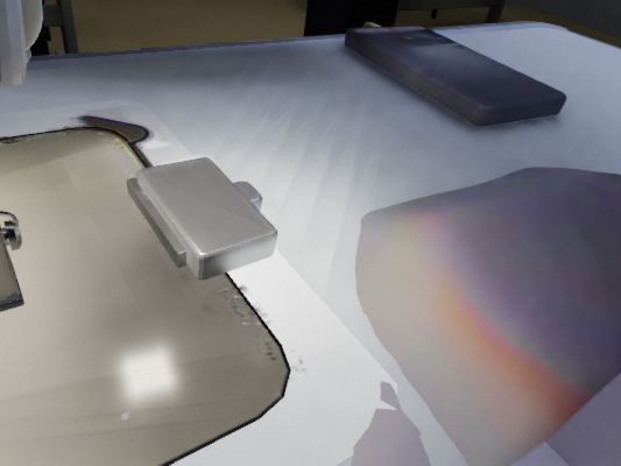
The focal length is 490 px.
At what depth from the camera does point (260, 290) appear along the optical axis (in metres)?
0.16

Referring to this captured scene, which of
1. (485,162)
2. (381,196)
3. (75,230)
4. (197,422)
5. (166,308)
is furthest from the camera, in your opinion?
(485,162)

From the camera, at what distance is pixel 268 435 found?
0.12 m

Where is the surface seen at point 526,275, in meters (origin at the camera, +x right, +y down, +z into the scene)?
(0.070, 0.014, 0.163)

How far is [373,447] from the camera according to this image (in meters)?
0.12

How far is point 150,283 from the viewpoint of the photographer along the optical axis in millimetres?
156

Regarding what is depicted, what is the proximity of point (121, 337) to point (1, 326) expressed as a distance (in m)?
0.03

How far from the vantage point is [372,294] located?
165 millimetres

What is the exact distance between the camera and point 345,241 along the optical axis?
18.7 centimetres

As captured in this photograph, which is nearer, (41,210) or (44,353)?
(44,353)

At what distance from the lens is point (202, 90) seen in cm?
28.3

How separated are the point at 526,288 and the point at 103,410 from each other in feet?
0.42

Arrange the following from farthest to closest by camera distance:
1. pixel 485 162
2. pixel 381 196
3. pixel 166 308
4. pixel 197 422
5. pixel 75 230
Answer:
pixel 485 162
pixel 381 196
pixel 75 230
pixel 166 308
pixel 197 422

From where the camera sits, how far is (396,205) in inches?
8.30

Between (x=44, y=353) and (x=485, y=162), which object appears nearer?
(x=44, y=353)

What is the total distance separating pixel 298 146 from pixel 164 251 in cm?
10.0

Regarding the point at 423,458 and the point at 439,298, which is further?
the point at 439,298

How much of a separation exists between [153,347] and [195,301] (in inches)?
0.83

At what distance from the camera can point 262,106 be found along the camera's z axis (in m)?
0.28

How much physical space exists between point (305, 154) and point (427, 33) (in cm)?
21.8

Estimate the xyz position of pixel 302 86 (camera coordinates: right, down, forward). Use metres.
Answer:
(-0.005, -0.091, 0.307)

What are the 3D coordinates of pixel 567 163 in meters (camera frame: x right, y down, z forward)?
(0.138, -0.037, 0.268)

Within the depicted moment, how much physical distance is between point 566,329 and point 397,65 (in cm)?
23.4
